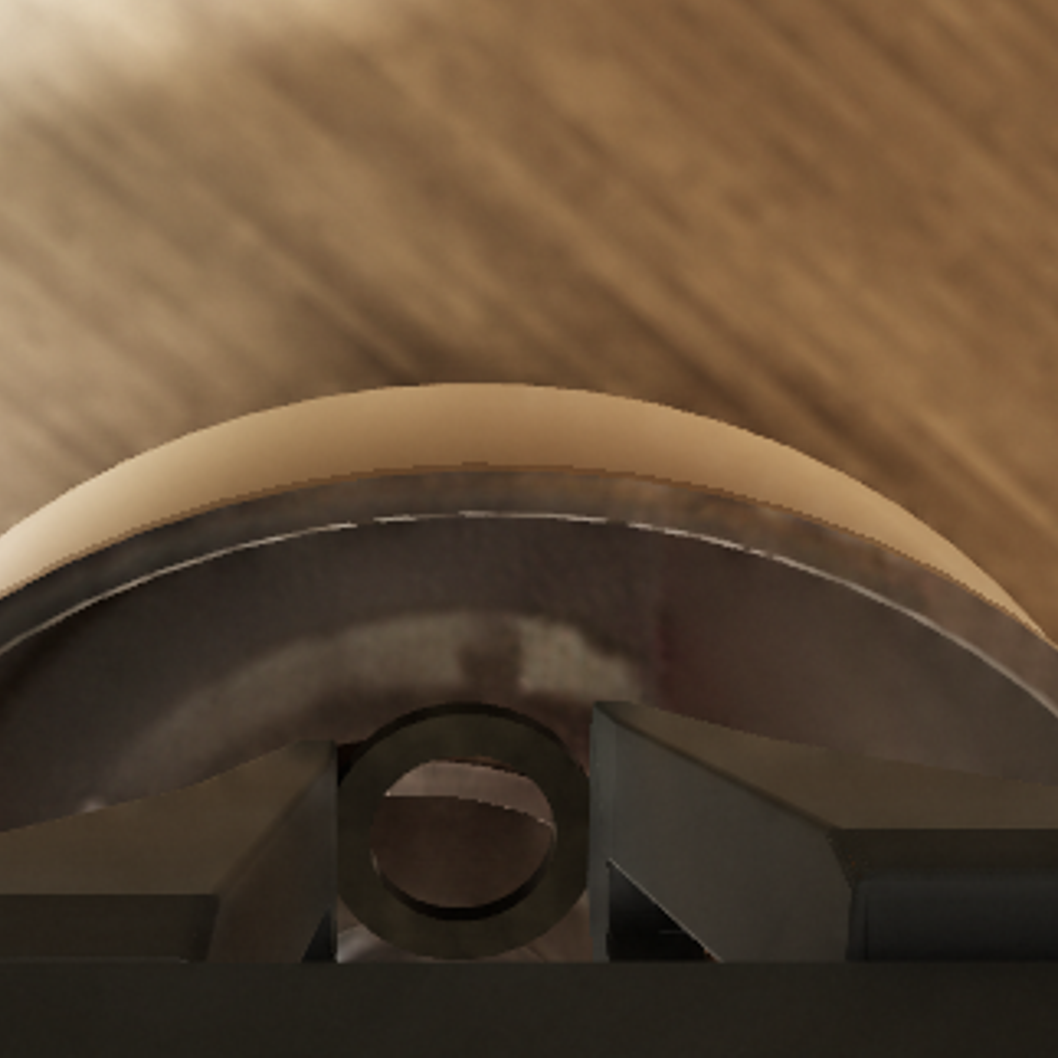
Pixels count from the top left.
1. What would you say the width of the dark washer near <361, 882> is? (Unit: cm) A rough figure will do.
2 centimeters
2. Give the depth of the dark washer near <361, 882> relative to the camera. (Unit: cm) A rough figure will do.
17 centimeters
